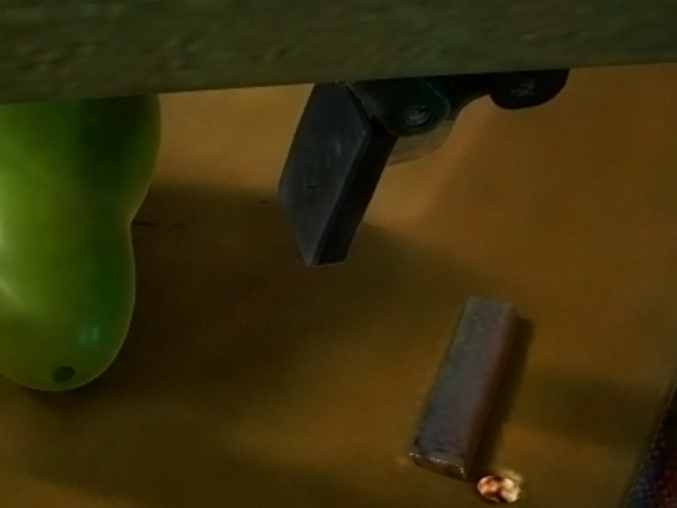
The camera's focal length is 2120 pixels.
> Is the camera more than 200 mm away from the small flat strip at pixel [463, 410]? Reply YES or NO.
YES.
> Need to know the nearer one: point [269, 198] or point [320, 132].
Comparing point [269, 198] and point [320, 132], the smaller distance from the camera belongs to point [320, 132].
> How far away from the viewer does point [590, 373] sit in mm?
In this image, the depth of point [590, 373] is roughly 430 mm.
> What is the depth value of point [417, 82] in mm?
Seen from the camera, point [417, 82] lies at a depth of 351 mm.
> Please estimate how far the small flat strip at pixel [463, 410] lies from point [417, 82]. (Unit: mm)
A straight line from the small flat strip at pixel [463, 410] to point [417, 82] would be 81 mm long.
